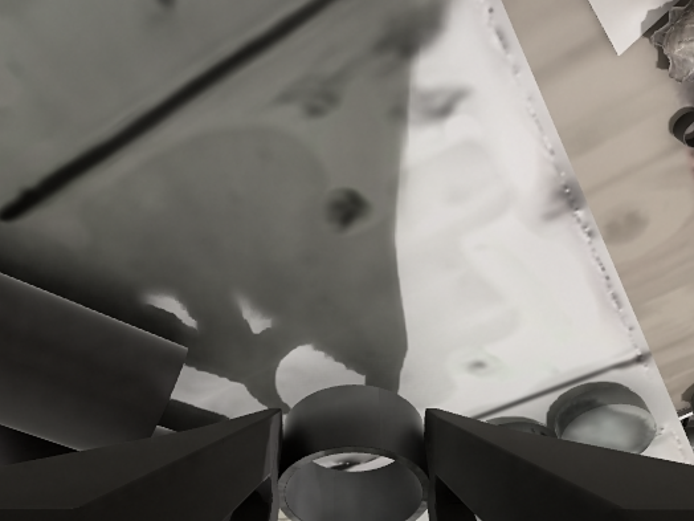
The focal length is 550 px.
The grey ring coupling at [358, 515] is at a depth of 11.5cm.
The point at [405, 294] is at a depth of 11.0cm.
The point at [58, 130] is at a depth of 9.2cm.
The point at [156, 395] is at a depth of 9.9cm.
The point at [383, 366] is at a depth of 12.1cm.
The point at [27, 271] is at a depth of 10.8cm.
